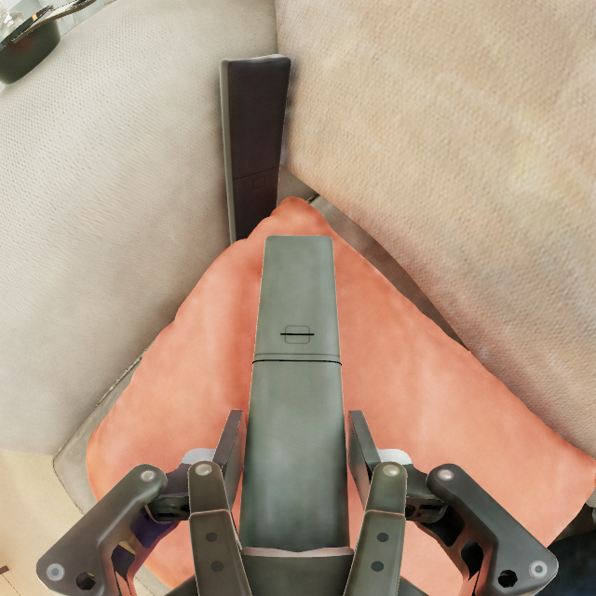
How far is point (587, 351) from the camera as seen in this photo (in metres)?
0.12

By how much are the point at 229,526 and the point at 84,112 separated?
24.8 centimetres

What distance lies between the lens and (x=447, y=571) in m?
0.10

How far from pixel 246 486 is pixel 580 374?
21.3 centimetres

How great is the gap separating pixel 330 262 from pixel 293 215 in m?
0.08

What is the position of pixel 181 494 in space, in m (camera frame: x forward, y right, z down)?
(0.076, -0.038, 0.064)

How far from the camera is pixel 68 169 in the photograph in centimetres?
15.1

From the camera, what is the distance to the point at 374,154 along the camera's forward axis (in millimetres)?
177

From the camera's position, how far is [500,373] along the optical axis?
191 millimetres

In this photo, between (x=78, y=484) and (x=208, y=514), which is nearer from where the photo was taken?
(x=208, y=514)

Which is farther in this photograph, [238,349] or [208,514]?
[238,349]

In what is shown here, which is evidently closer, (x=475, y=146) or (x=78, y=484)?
(x=475, y=146)

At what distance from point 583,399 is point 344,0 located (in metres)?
0.32

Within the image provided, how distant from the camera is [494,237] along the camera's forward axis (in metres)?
0.15

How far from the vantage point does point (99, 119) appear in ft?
0.48

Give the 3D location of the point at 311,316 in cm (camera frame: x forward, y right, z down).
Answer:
(15.2, 0.7, 0.9)

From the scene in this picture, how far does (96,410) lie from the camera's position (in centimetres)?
30.5
